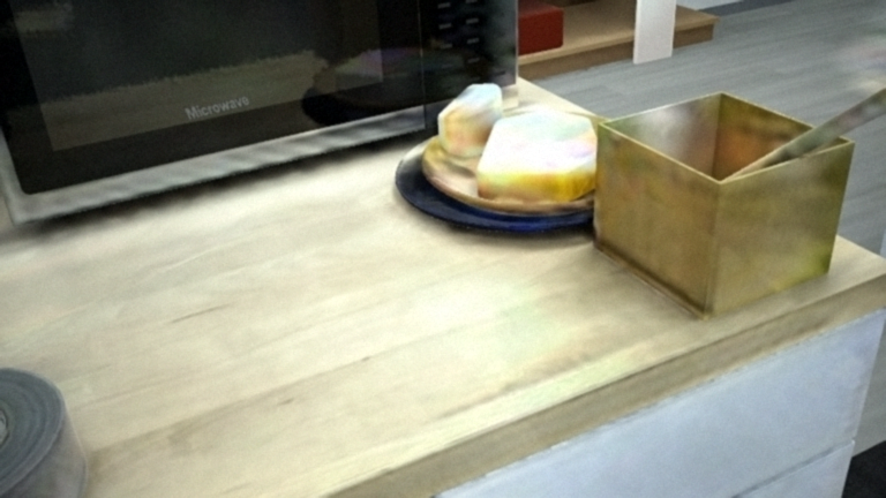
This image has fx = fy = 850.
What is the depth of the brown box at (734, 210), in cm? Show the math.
Real size ≈ 18.3 cm
Edges: (595, 182), (836, 231)
Size in pixels = √((836 - 595)² + (231 - 182)²) = 246 px
Depth = focal length × real size / size in pixels = 850 × 18.3 / 246 = 63.2 cm
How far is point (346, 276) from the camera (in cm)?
69.5
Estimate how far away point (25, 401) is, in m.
0.495
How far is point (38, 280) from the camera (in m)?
0.714
